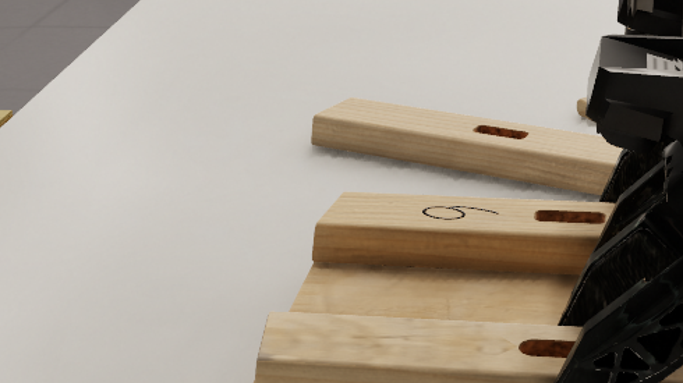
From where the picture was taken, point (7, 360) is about 53 centimeters away.
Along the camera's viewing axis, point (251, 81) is 83 centimeters out.
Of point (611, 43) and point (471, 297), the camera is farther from point (471, 297).
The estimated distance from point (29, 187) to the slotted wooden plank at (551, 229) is 30 centimeters.
